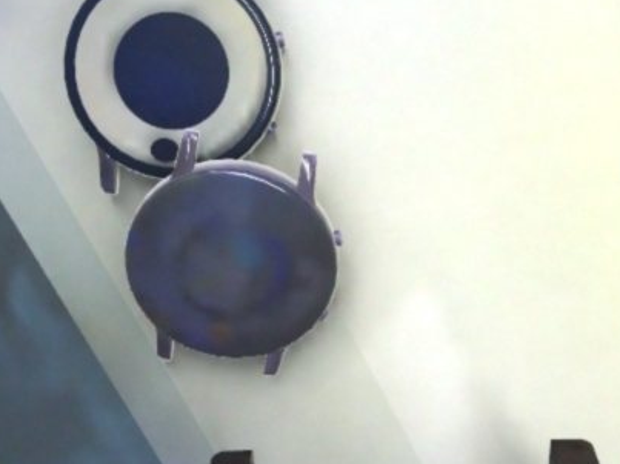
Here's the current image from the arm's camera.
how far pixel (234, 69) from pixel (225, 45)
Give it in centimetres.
0.6
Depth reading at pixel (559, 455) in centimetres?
16.3
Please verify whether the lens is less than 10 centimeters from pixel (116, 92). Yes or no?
No
